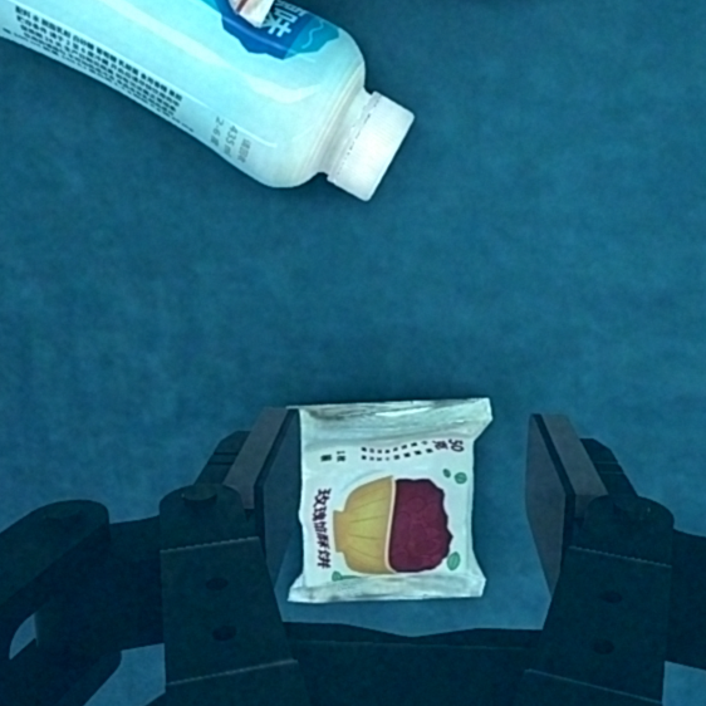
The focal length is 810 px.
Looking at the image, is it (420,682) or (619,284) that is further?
(619,284)

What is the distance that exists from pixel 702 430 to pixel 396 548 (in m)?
0.158

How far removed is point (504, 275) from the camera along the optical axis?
0.371 metres

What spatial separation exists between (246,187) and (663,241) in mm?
191

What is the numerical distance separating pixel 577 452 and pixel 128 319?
0.964 feet

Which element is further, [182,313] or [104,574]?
[182,313]

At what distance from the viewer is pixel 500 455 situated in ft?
1.304

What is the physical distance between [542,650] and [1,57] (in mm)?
366

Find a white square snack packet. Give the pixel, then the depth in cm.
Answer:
(363,532), 38.5 cm

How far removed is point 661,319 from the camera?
37.1 centimetres

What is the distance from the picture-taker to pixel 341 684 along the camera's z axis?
0.085 meters

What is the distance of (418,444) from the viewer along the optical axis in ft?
1.208

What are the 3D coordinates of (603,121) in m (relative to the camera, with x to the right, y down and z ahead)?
(0.110, -0.102, 0.347)

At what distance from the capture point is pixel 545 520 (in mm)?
141

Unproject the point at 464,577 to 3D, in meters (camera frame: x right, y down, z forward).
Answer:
(0.055, 0.111, 0.402)

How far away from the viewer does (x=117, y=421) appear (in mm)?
408

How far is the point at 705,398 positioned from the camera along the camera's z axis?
1.249 ft

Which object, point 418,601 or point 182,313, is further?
point 418,601
